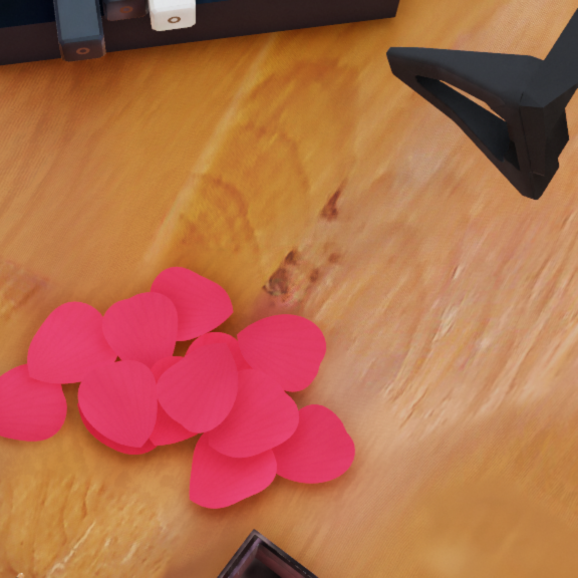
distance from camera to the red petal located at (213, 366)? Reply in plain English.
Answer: I'd estimate 0.620 m.
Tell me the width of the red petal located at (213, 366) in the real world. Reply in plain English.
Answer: Roughly 0.036 m.
